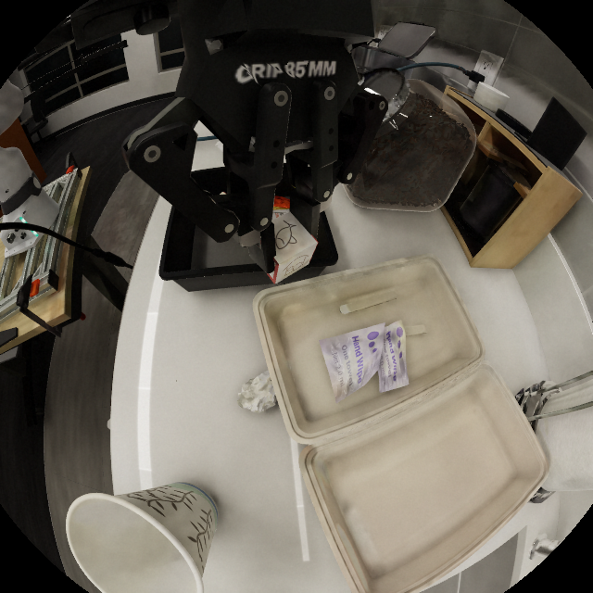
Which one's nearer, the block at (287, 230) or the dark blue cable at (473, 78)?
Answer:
the block
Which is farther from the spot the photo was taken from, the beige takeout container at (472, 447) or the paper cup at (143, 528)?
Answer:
the beige takeout container
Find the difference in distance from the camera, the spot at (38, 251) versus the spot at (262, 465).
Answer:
19.6cm
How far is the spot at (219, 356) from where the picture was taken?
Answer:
23.0cm
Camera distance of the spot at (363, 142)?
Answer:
11.7cm
